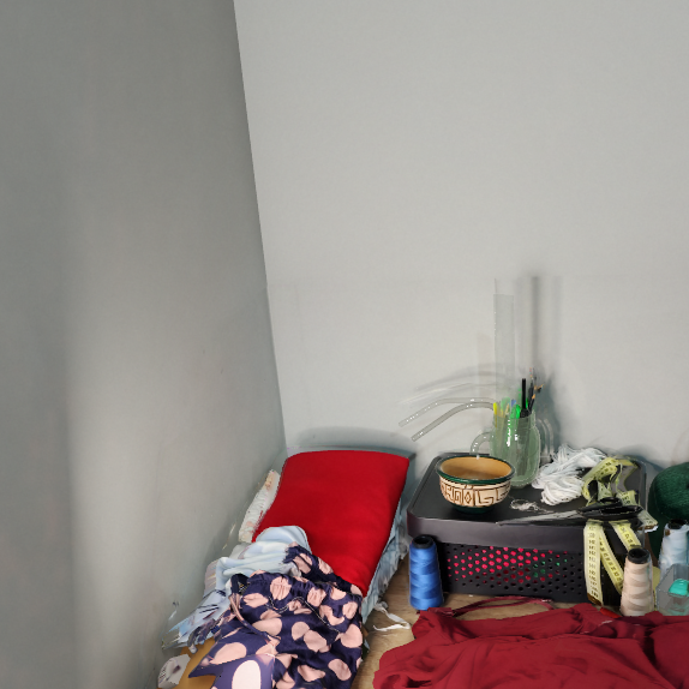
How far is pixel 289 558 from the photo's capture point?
1.35 metres

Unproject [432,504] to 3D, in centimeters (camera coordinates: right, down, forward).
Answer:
(14.2, 25.8, 155.0)

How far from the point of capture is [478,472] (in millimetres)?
1568

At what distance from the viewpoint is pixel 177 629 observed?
4.338 ft

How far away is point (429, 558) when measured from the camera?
146.6 cm

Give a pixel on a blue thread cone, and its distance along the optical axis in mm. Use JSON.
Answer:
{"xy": [431, 592], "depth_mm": 1477}

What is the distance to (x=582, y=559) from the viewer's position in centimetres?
144.6

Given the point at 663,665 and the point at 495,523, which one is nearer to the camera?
the point at 663,665

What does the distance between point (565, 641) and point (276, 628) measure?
39.6cm

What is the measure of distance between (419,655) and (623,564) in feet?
1.13

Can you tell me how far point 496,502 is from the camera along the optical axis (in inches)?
58.42

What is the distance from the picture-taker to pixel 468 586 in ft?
4.98

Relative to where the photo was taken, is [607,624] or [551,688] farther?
[607,624]

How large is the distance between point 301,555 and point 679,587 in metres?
0.56

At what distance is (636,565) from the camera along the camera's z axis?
1373 mm

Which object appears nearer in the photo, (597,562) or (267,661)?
(267,661)

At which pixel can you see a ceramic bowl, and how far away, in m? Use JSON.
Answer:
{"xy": [474, 483], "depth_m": 1.457}

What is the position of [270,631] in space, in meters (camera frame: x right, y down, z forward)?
(-0.098, 0.382, 1.262)

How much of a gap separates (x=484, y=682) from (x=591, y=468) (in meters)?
0.51

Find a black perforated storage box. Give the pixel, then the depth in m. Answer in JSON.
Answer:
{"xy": [571, 597], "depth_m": 1.471}
